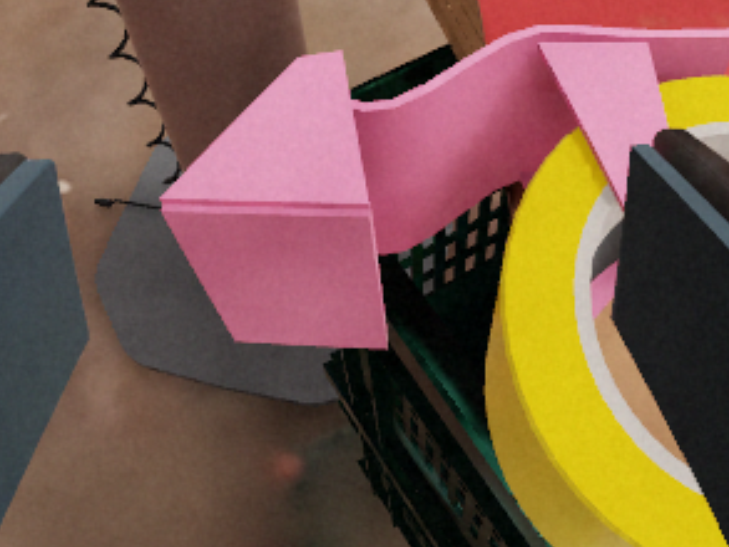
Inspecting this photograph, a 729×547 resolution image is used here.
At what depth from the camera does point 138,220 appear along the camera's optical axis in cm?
112.3

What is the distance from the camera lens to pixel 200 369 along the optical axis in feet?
3.26

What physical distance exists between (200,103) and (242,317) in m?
0.60

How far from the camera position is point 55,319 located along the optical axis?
0.07 m

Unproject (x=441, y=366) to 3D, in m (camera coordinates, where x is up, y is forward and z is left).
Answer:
(-0.041, 0.341, -0.033)

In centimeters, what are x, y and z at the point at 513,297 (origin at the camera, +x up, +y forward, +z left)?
(-0.4, 13.8, -2.6)

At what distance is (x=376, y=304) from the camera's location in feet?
0.56

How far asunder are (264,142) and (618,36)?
0.08 m

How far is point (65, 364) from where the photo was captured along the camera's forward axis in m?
0.08

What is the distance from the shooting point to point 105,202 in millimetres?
1142

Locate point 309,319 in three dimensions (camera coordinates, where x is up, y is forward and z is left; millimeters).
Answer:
(-11, 180, 13)

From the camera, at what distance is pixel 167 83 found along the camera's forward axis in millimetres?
732

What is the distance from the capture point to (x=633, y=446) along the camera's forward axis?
12.4cm

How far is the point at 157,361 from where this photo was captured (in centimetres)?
100.2
